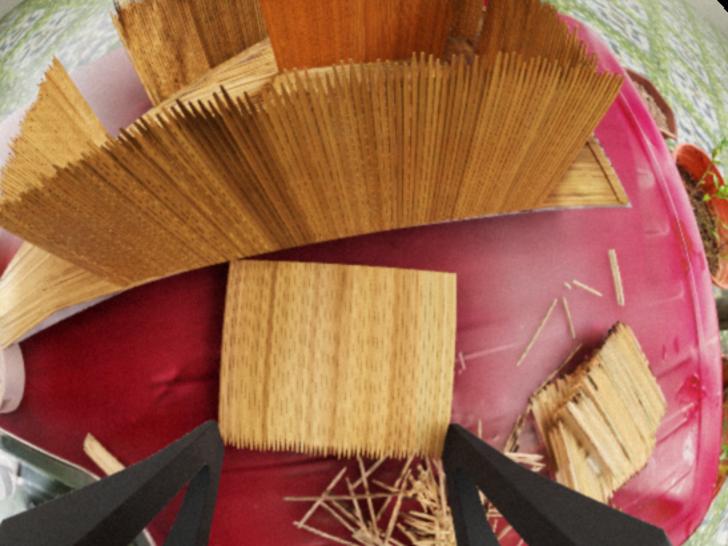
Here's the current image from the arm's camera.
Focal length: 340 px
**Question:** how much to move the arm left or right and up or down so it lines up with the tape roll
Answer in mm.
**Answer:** 168 to the left, 4 up

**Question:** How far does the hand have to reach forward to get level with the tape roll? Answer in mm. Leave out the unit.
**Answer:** 12

